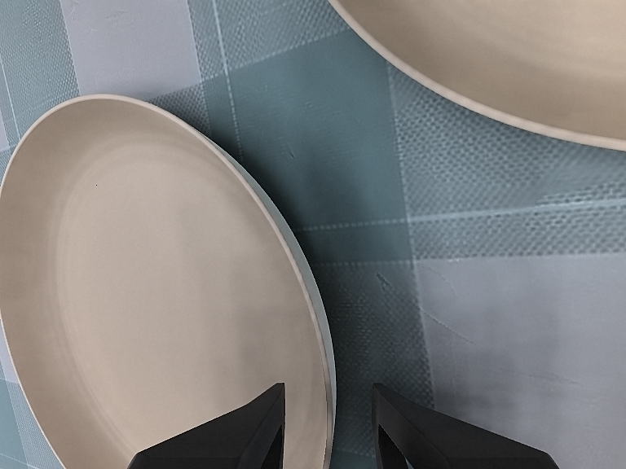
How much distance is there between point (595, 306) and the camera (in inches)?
4.76

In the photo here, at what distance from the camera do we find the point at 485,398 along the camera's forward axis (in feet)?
0.463

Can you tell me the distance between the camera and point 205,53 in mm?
173

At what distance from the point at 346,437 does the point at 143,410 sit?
0.114m

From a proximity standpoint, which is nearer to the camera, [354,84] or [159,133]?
[354,84]

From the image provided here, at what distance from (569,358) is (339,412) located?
8.2cm

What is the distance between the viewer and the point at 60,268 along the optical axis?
0.796 ft

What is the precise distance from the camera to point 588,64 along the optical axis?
9.9 centimetres

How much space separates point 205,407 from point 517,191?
15.8 cm

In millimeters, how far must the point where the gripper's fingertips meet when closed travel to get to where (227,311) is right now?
57

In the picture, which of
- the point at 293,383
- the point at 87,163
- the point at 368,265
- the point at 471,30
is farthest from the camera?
the point at 87,163

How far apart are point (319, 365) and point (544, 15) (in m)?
0.124

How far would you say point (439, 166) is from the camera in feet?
0.444

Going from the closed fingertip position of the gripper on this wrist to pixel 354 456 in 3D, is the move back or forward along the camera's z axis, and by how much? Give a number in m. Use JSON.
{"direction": "forward", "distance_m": 0.019}

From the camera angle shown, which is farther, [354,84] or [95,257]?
[95,257]

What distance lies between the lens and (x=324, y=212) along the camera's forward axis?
159mm

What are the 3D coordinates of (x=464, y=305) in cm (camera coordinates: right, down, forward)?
(4.6, 2.2, 13.9)

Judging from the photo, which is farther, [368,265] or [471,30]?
[368,265]

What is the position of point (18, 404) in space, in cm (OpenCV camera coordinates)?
(-20.3, 11.7, 31.4)

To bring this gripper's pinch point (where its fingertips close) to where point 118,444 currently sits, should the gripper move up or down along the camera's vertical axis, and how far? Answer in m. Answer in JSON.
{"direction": "down", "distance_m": 0.055}

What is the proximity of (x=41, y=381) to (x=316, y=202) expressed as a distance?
7.63 inches

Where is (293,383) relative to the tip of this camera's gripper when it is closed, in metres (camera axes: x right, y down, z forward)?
(-0.012, 0.001, 0.022)

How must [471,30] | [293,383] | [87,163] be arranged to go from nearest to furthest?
[471,30] → [293,383] → [87,163]

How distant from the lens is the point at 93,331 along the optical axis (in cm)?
24.0

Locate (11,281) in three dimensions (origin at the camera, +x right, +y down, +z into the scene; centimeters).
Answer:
(-15.8, 2.5, 23.9)

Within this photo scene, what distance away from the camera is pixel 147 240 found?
8.02 inches

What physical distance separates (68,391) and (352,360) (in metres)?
0.176
